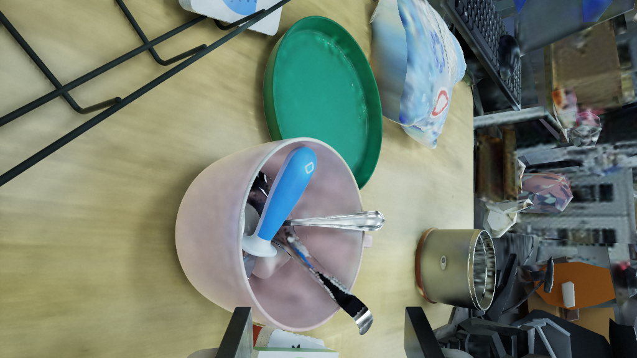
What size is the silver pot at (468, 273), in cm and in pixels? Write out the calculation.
Actual size ≈ 11.0 cm
Edge pixels: (453, 305), (456, 229)
Apparent size = √((456 − 453)² + (305 − 229)²) = 76 px
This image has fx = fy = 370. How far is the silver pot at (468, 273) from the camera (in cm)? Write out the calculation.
Depth = focal length × actual size ÷ apparent size = 370 × 11.0 ÷ 76 = 53.6 cm
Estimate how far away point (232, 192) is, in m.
0.211
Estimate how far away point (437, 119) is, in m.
0.493
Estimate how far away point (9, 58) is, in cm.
19.9
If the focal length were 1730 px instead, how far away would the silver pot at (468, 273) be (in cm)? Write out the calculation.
Depth = focal length × actual size ÷ apparent size = 1730 × 11.0 ÷ 76 = 250.4 cm
